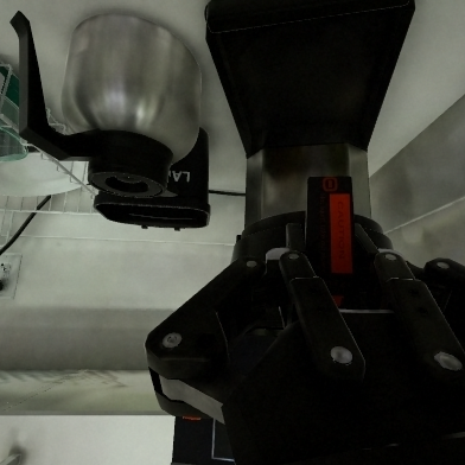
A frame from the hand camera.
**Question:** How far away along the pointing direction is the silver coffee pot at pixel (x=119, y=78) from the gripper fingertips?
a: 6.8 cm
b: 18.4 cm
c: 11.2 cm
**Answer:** b

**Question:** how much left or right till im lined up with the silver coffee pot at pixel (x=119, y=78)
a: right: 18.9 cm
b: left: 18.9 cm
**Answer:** b

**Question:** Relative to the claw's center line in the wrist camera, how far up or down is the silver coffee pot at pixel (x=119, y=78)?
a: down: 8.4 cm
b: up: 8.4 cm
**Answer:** b

